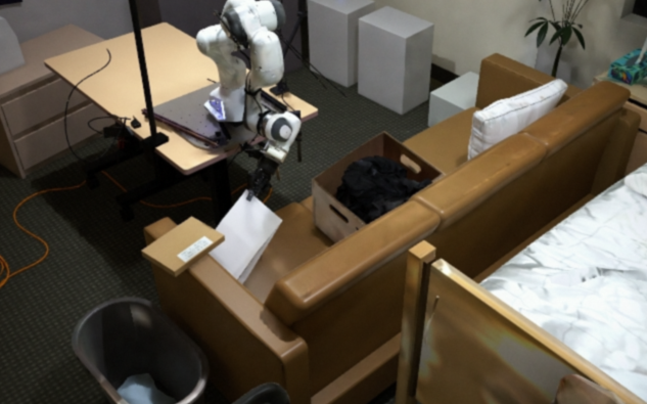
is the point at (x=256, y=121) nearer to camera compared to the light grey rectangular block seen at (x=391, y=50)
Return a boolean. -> True
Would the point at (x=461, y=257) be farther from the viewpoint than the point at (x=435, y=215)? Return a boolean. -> True
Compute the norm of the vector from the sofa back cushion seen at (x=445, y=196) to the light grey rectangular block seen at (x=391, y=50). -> Straight line: 2.01 m.
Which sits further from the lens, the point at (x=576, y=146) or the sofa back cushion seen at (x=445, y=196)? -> My answer is the point at (x=576, y=146).
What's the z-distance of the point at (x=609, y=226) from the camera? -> The camera is 2.50 m from the point at (x=609, y=226).
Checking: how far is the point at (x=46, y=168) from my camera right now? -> That's 4.02 m.
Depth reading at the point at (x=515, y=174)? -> 2.53 m.
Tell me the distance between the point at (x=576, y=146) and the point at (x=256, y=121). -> 1.29 m
